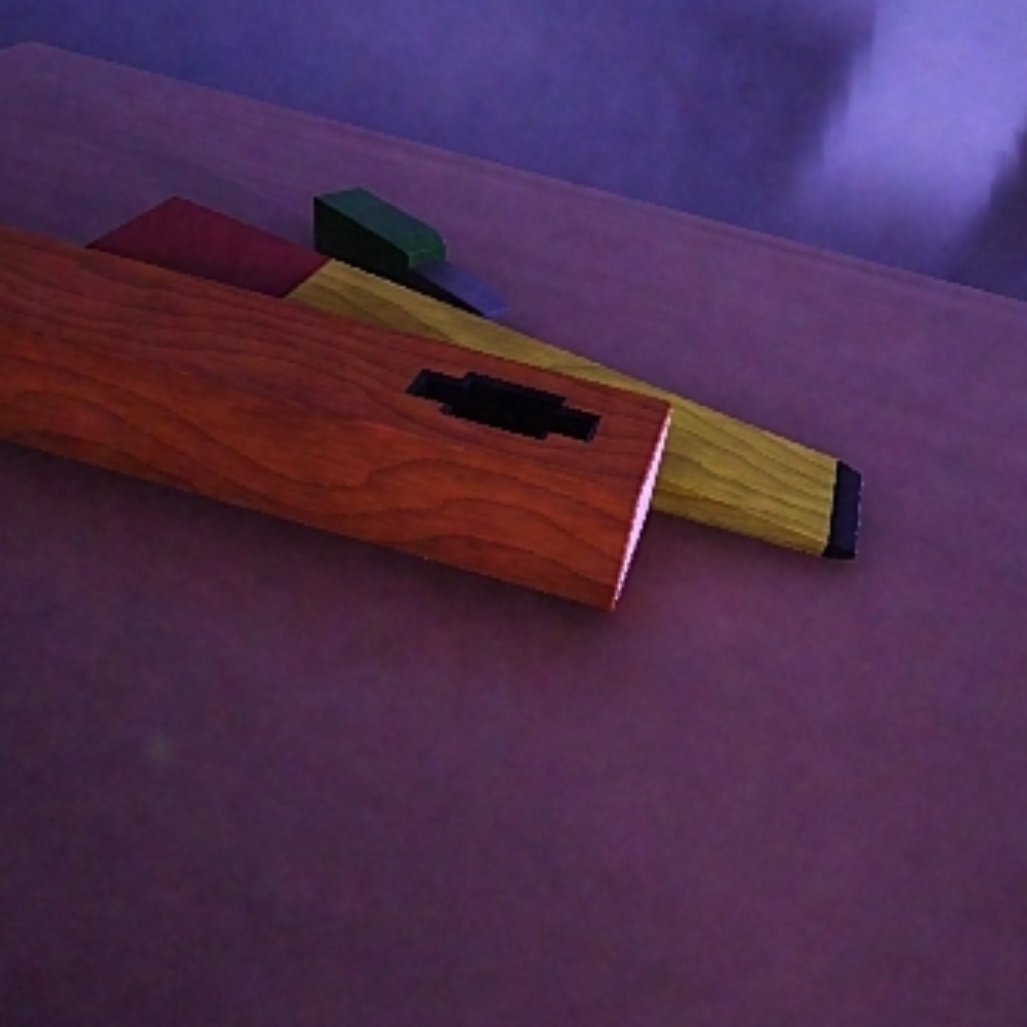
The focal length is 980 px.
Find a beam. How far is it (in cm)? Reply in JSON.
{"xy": [361, 395], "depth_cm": 13.2}
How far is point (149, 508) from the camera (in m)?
0.140
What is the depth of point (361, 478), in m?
0.133
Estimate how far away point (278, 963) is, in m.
0.094
